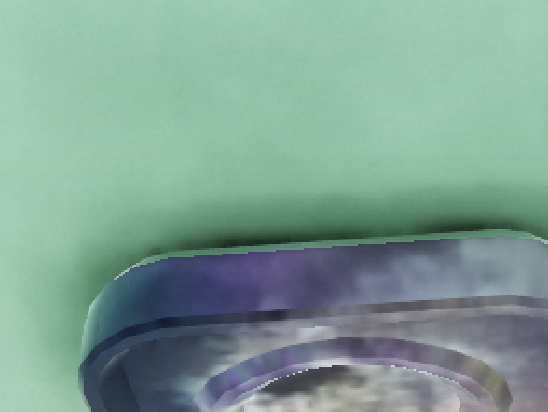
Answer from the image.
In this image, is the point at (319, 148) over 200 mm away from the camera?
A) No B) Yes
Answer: A
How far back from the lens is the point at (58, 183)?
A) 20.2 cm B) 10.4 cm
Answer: B
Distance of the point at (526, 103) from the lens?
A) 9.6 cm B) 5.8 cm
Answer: A
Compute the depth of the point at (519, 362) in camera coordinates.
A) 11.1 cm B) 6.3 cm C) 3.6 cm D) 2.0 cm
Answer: A
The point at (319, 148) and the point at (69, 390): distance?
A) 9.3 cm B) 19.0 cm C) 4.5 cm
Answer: C
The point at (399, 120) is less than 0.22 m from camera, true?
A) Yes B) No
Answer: A
